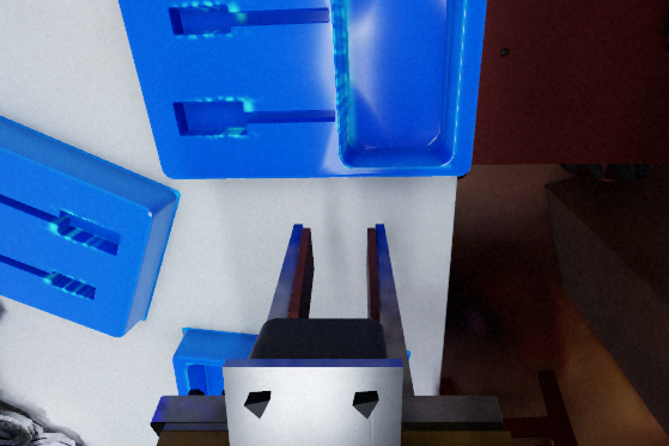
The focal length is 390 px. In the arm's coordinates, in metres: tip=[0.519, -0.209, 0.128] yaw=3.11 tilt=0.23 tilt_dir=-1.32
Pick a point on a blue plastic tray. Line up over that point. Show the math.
Blue plastic tray: at (99, 273)
Where the gripper would land: (349, 198)
Error right in the picture ≈ -0.133 m
Error up in the picture ≈ -0.038 m
Picture right, in the arm's axes = (cos(yaw), sin(yaw)) = (cos(3.11), sin(3.11)) = (-1.000, 0.032)
Picture up, in the arm's axes = (-sin(yaw), cos(yaw)) = (-0.032, -1.000)
Move = error right × picture right + error up × picture up = -0.133 × (-1.000, 0.032) + (-0.038) × (-0.032, -1.000) = (0.134, 0.034) m
Goal = tip + move = (0.519, -0.209) + (0.134, 0.034) = (0.653, -0.175) m
Distance to move = √(0.134² + 0.034²) = 0.138 m
Lined up before the move (within 0.02 m)? 0.138 ≥ 0.02, so no
